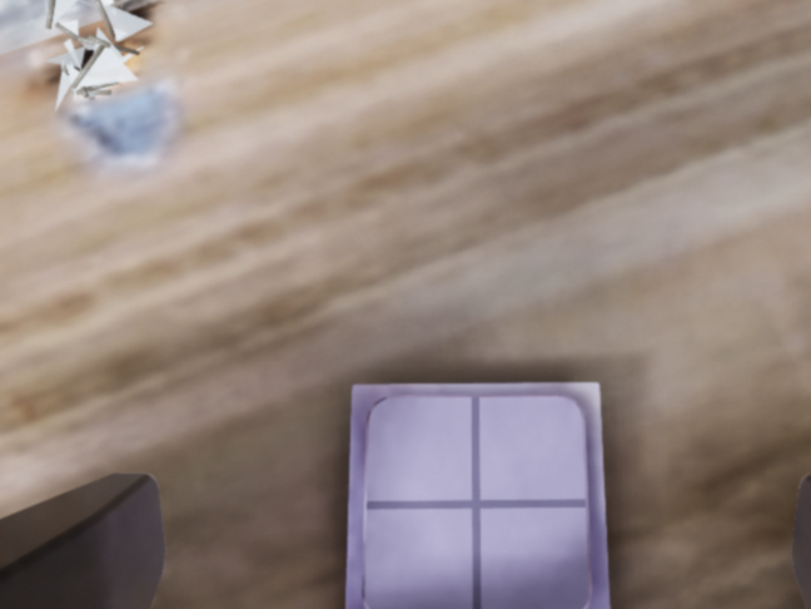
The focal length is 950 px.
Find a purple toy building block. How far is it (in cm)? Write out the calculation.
Pixel: (454, 470)
Endpoints: (347, 515), (605, 512)
Span in pixels = √((605 - 347)² + (515 - 512)²) = 258 px
Actual span ≈ 3.2 cm
Depth = focal length × actual span / span in pixels = 950 × 3.2 / 258 = 11.8 cm
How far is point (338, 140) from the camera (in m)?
0.152
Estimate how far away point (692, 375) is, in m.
0.141
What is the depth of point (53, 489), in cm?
13.6
